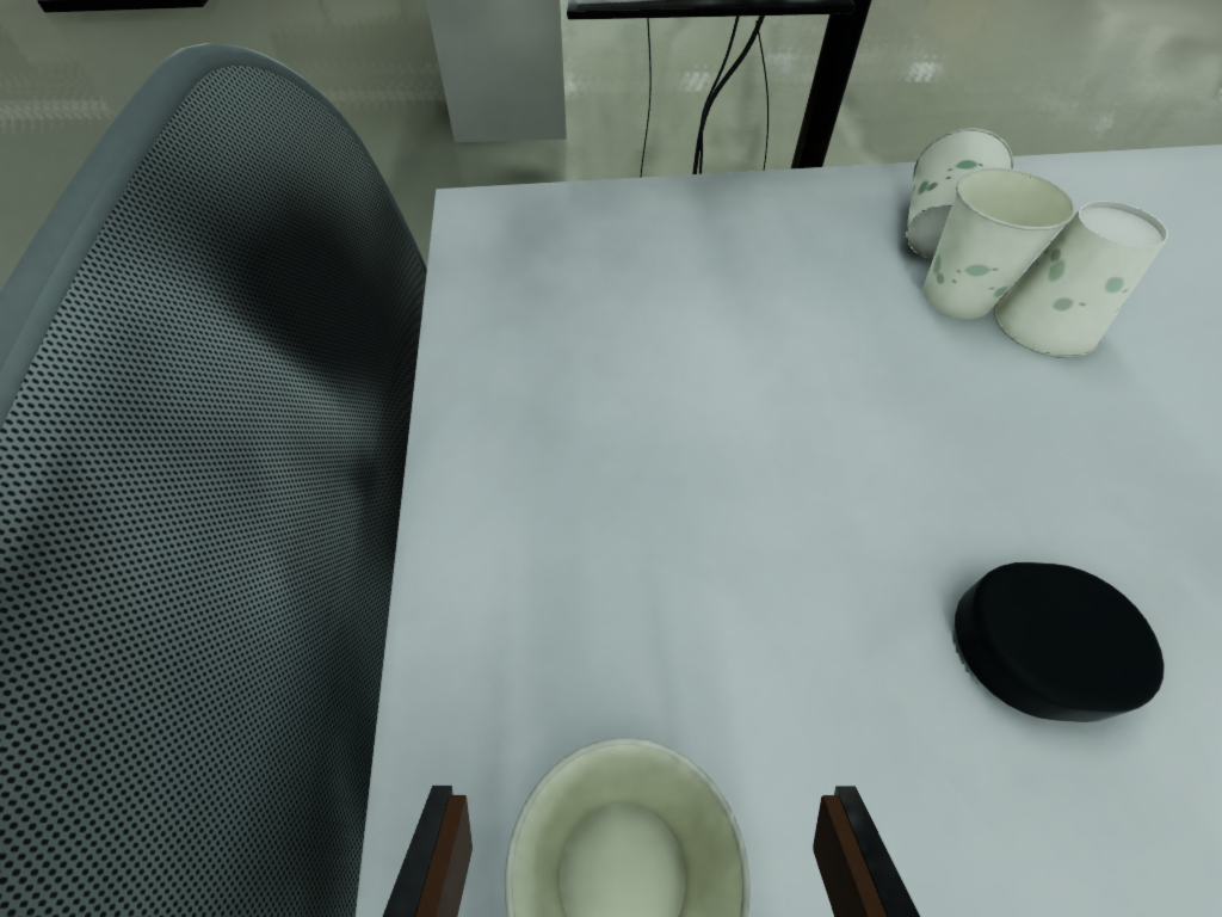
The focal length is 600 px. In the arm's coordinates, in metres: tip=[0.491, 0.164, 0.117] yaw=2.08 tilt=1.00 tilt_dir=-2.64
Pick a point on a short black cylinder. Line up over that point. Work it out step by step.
Short black cylinder: pixel (1007, 616)
Going straight down, the gripper lands at: (624, 859)
Gap right in the image: about 0.184 m
Gap up in the image: about 0.095 m
Image right, in the arm's axes = (cos(yaw), sin(yaw)) = (cos(2.08), sin(2.08)) = (-0.487, 0.873)
Image up, in the arm's axes = (-sin(yaw), cos(yaw)) = (-0.873, -0.487)
Move = gap right * image right + gap up * image up = 0.184 * (-0.487, 0.873) + 0.095 * (-0.873, -0.487) = (-0.173, 0.114) m
Goal = tip + move = (0.491, 0.164) + (-0.173, 0.114) = (0.318, 0.278) m
Distance to move = sqrt((-0.173)^2 + 0.114^2) = 0.207 m
Lined up before moving (within 0.02 m)? 0.207 >= 0.02, so no
